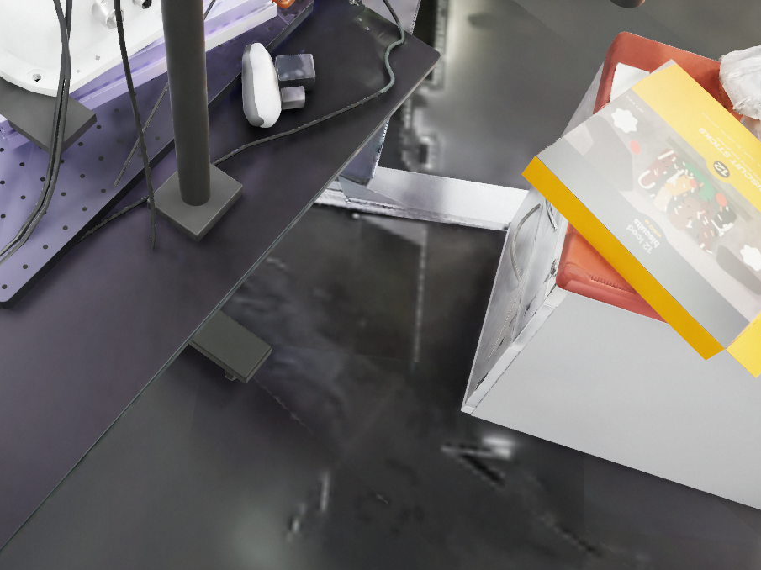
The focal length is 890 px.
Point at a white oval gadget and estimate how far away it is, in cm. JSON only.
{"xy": [264, 80], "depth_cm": 87.1}
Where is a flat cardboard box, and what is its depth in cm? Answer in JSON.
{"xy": [676, 213], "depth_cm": 104.5}
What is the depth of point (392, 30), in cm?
95.4
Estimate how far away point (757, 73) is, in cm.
112.0
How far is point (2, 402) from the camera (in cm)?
74.9
